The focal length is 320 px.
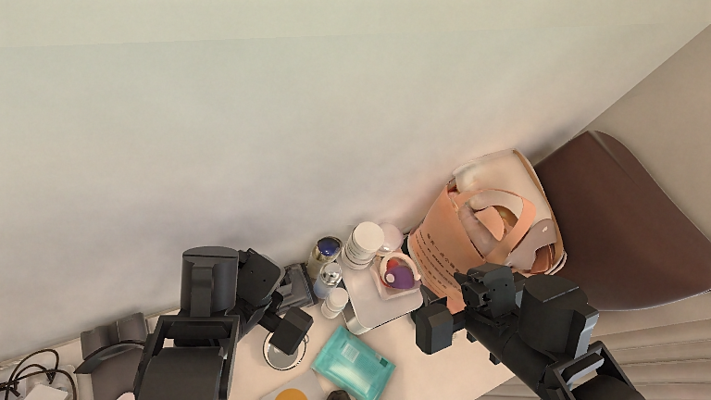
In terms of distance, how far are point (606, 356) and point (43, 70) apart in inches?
20.80

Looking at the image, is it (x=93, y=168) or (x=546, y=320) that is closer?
(x=93, y=168)

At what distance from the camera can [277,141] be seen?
0.347m

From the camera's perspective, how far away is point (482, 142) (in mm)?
559

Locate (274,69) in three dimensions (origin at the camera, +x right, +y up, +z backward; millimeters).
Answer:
(-67, 108, -267)

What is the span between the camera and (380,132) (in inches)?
16.18

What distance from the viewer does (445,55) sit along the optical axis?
1.087 ft

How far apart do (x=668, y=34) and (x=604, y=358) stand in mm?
482

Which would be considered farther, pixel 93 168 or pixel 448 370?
pixel 448 370

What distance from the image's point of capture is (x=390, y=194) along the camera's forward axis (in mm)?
606

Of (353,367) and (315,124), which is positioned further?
(353,367)

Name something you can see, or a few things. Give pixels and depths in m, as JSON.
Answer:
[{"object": "cosmetic bottle", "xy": [328, 277], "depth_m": 0.638}, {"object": "dark curved holder", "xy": [84, 368], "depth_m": 0.551}, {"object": "teal wipes packet", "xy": [358, 373], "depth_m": 0.673}, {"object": "purple rounded teardrop", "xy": [392, 278], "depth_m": 0.652}]

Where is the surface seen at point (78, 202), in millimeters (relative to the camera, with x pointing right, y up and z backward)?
(-269, -2, -313)

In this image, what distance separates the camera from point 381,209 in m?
0.659

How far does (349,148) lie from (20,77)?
11.55 inches

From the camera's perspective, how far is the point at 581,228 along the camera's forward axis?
0.565 meters

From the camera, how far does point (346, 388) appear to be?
660 millimetres

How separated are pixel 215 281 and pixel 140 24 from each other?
0.236 meters
